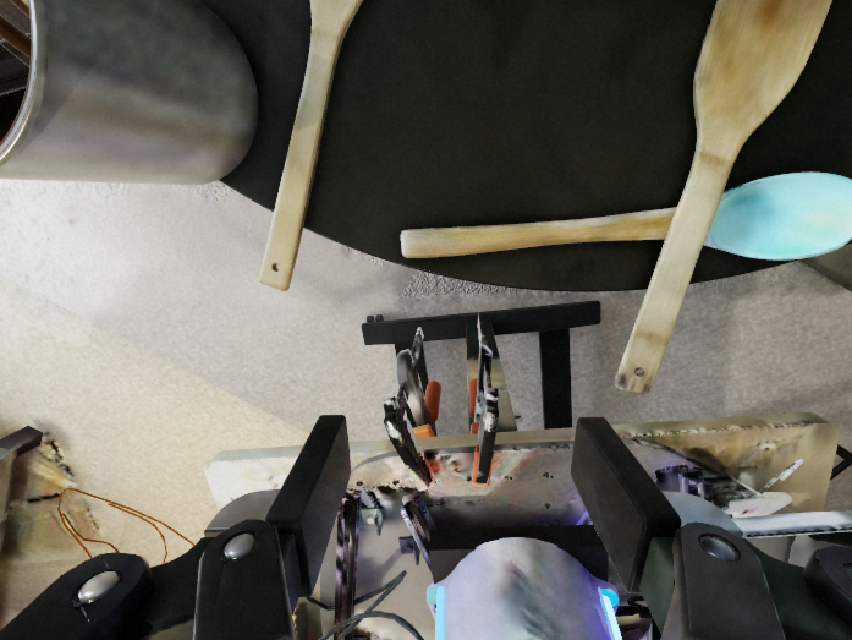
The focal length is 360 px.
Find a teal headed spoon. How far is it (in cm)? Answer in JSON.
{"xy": [815, 207], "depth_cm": 24.5}
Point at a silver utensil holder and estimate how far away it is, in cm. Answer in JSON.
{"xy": [154, 87], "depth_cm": 18.3}
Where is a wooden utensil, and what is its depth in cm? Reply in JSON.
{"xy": [740, 93], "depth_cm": 23.9}
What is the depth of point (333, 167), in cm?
28.4
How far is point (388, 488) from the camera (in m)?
0.394
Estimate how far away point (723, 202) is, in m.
0.265
